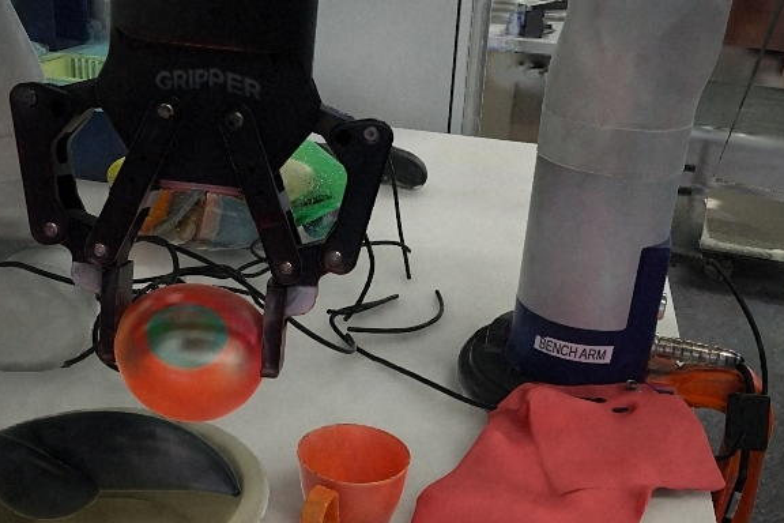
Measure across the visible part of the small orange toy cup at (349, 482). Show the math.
Actual size ≈ 5.4 cm
Edge pixels: (300, 484), (405, 480)
Apparent size = √((405 - 300)² + (484 - 480)²) = 105 px
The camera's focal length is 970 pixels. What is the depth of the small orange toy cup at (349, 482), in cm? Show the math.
Distance from the camera = focal length · actual size / apparent size = 970 · 5.4 / 105 = 49.9 cm
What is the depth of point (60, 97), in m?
0.350
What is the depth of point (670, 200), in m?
0.600
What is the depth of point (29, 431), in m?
0.464
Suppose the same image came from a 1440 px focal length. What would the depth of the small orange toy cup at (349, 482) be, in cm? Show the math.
Distance from the camera = focal length · actual size / apparent size = 1440 · 5.4 / 105 = 74.1 cm
